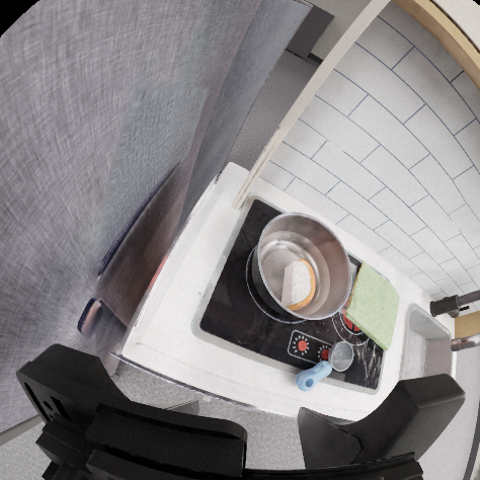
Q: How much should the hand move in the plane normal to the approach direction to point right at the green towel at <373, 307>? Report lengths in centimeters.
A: Go 16.8 centimeters right and 1.4 centimeters down.
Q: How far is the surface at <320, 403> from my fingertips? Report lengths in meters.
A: Something like 0.152 meters.
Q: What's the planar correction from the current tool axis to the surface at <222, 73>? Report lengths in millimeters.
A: The gripper should go 55 millimeters left and 333 millimeters up.
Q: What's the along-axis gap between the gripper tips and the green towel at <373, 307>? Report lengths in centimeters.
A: The green towel at <373, 307> is 18.5 centimeters ahead.
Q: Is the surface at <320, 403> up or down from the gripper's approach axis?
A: In the gripper's own frame, pointing straight at the surface at <320, 403> requires the gripper to move down.
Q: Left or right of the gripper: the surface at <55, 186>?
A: left
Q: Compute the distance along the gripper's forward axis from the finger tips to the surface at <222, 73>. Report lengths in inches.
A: Looks like 9.2 inches.
